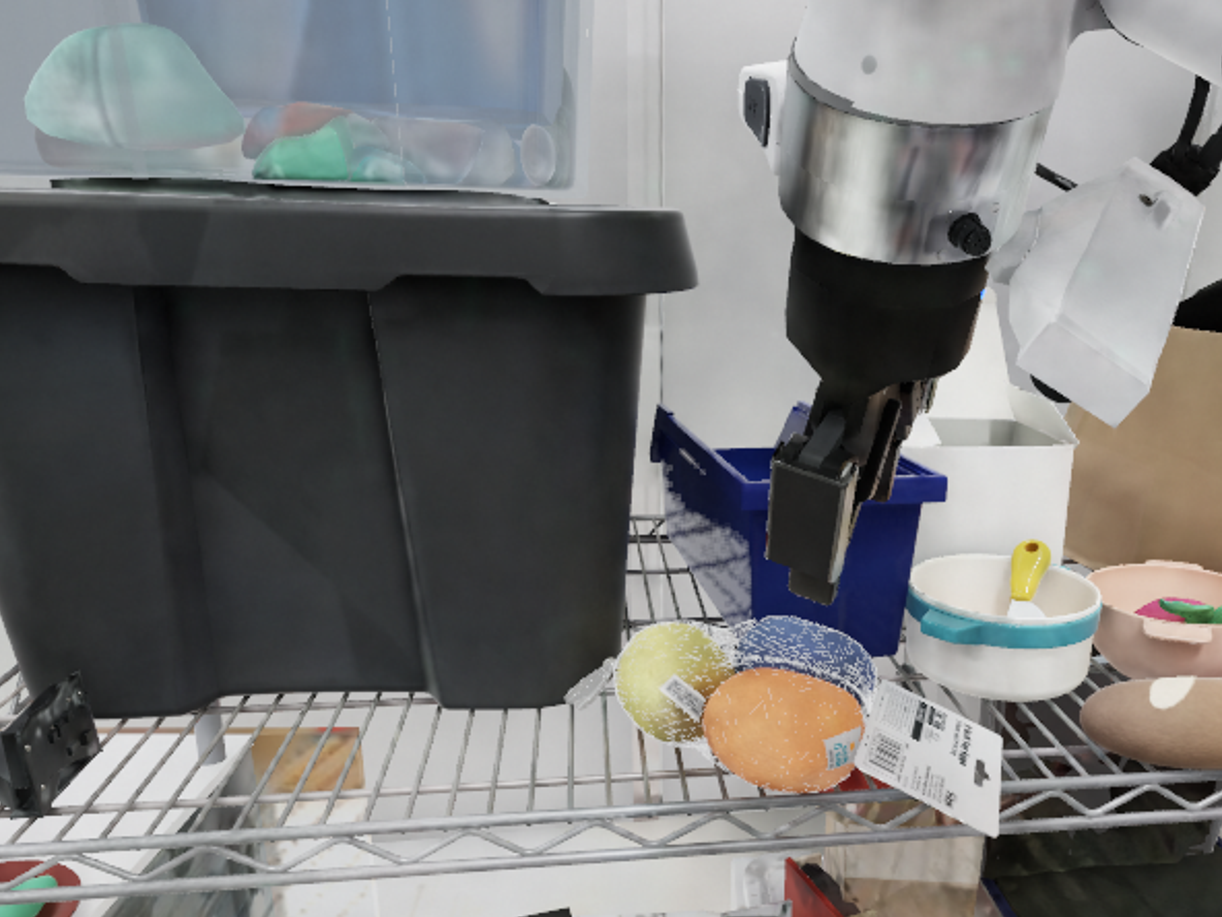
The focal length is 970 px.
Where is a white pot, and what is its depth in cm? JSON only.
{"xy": [954, 620], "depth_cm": 59.9}
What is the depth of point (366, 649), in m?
0.586
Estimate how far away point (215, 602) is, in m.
0.566
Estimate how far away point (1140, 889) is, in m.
1.017
